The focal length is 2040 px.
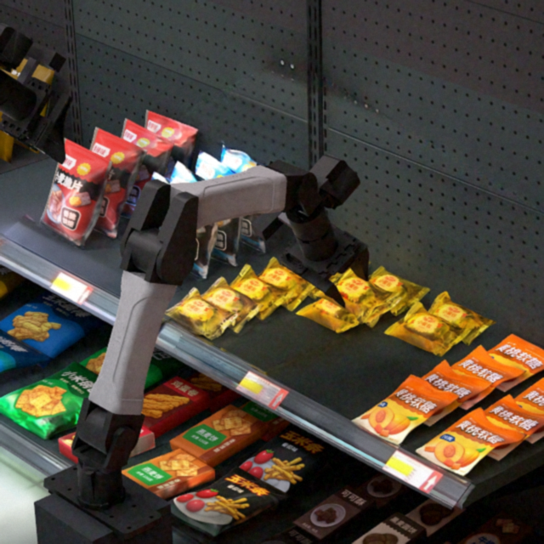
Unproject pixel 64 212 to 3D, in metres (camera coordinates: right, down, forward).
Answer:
(-0.365, -0.104, 3.570)

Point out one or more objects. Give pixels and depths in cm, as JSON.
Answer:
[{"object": "black snack bag", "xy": [241, 501], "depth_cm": 333.3}, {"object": "cocoa box", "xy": [337, 510], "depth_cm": 332.8}]

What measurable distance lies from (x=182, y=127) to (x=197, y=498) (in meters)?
0.71

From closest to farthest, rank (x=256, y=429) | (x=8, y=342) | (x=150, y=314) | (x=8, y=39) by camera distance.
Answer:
(x=150, y=314) → (x=8, y=39) → (x=256, y=429) → (x=8, y=342)

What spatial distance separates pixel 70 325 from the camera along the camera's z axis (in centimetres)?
390.0

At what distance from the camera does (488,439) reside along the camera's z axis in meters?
2.89

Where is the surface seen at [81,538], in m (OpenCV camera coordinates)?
(-0.268, 0.374, 2.857)

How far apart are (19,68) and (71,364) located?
2.035ft

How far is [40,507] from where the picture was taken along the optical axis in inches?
114.98

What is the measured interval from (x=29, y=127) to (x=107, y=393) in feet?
2.08

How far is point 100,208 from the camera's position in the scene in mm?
3566

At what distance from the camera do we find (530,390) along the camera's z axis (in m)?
3.04

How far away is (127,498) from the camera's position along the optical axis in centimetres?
291.6

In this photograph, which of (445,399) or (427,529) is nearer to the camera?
(445,399)

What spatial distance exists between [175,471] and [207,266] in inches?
13.92

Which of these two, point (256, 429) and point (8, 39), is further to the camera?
point (256, 429)

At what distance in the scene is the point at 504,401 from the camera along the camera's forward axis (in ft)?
9.87

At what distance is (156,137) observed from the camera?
143.75 inches
